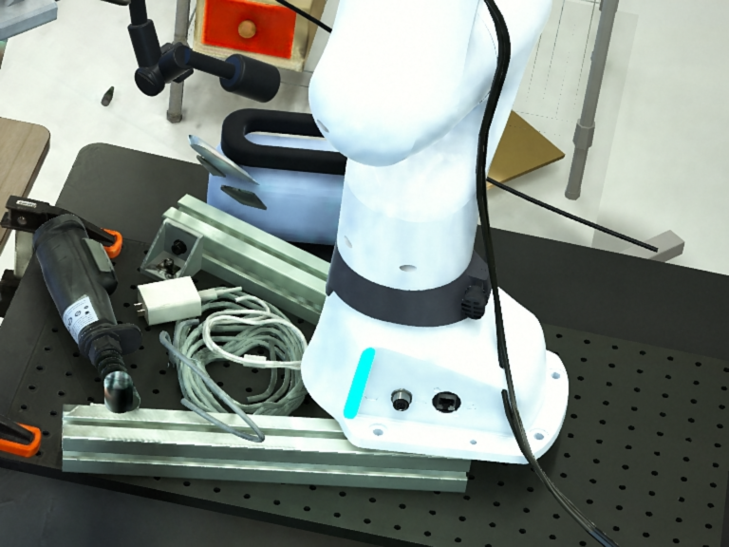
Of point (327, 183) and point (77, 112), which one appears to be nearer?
point (327, 183)

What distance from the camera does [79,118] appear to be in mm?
3801

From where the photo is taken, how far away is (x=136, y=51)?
259.6 centimetres

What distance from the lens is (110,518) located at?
2.233m

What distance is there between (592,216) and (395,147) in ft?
5.784

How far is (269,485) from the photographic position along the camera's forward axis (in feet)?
7.433

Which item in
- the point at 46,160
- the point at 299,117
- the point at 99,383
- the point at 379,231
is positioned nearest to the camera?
the point at 379,231

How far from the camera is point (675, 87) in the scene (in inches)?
157.75

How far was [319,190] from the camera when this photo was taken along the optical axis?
2.467 meters

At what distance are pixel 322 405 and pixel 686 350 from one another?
1.261 feet

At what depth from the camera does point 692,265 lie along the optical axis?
3.699m

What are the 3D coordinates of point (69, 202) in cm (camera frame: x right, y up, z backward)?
(-27.1, 6.5, -253.4)

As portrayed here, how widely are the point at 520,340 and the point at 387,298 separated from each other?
0.129m

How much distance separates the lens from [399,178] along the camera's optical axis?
2.141m

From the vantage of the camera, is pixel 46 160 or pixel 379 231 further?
pixel 46 160

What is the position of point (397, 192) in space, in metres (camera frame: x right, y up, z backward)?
(0.025, 0.063, -2.139)

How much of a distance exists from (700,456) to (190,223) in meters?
0.494
